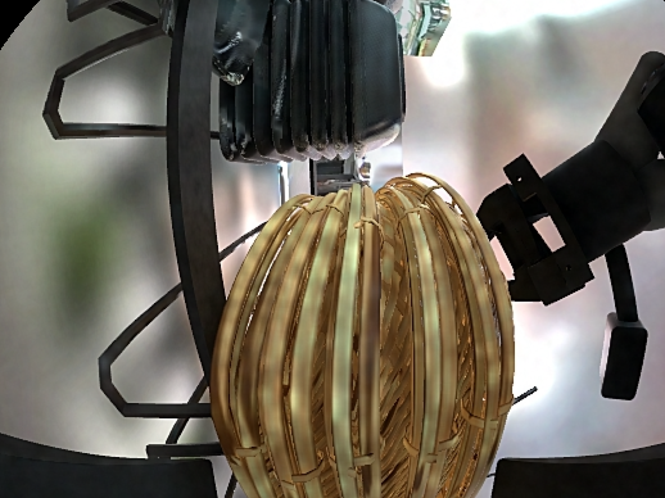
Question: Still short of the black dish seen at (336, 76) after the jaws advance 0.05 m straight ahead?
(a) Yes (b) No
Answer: b

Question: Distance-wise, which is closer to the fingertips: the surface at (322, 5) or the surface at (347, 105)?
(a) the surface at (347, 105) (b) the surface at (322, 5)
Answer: a

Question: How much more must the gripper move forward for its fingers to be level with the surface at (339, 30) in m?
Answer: 0.017 m

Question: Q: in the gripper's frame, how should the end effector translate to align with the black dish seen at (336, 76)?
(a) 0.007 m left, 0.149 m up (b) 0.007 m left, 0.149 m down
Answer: a

